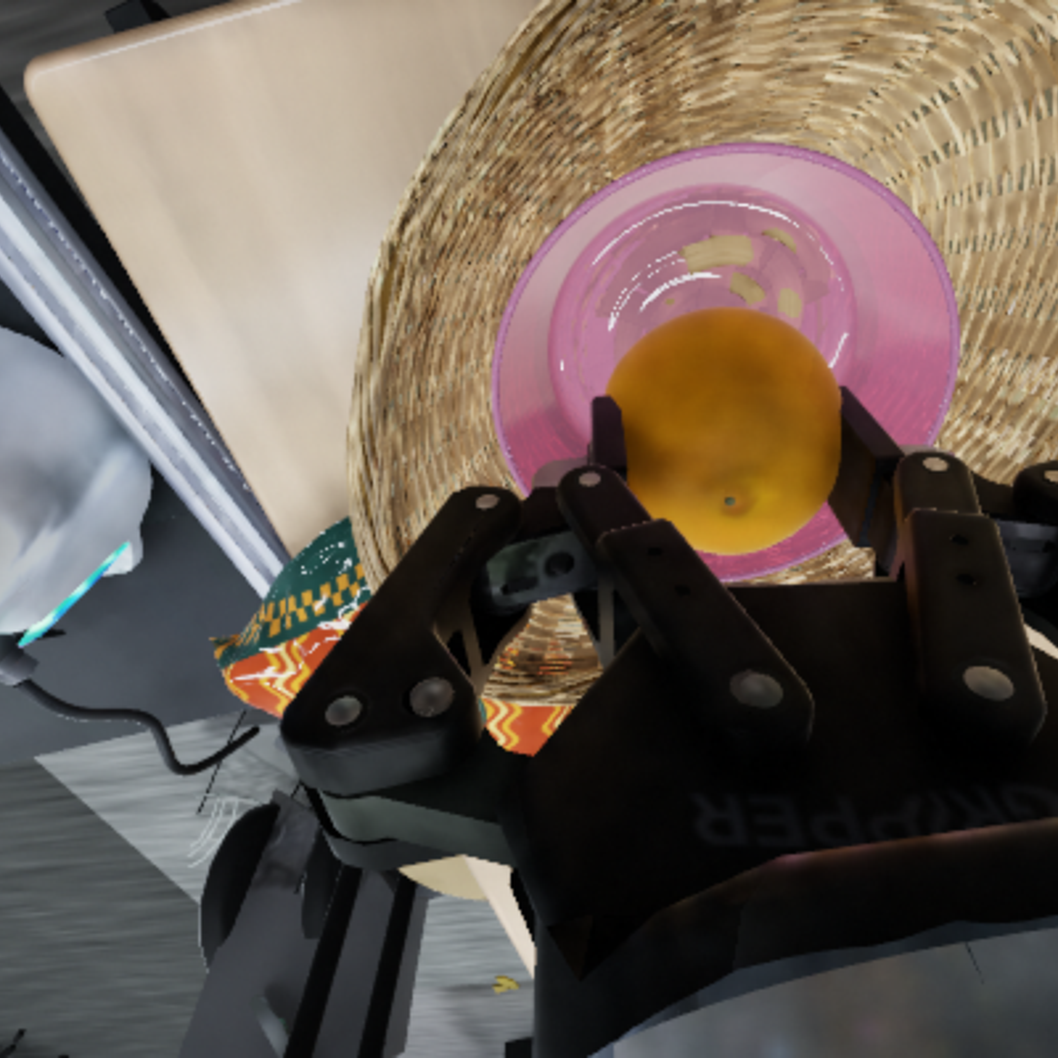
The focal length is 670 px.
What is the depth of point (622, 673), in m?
0.087
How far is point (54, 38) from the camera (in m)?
1.009
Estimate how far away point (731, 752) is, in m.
0.074
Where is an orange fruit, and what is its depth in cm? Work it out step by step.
Pixel: (710, 376)
Edge pixels: (704, 306), (759, 549)
Size in the image = √((759 − 704)² + (549 − 306)²) = 249 px
Real size ≈ 5.5 cm
Distance from the camera = focal length × real size / size in the image = 670 × 5.5 / 249 = 14.8 cm
